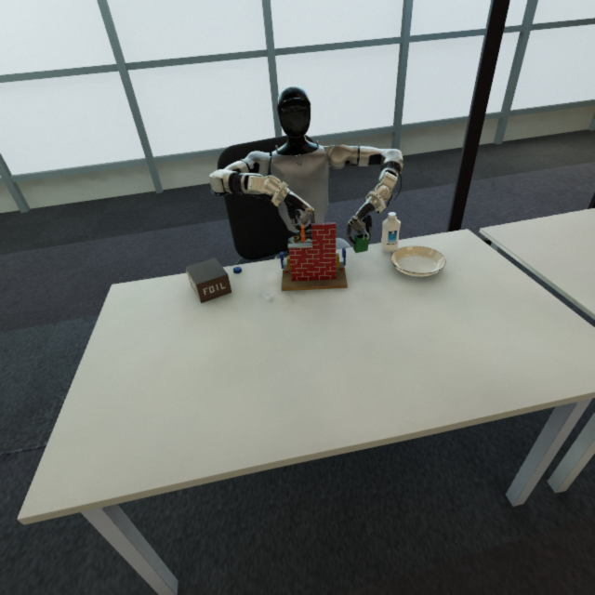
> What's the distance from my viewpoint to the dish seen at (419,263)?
4.3 feet
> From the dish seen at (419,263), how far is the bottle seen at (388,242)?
0.5 feet
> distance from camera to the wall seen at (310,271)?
4.0 feet
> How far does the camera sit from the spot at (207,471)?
2.5 feet
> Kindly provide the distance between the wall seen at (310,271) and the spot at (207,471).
2.3 feet
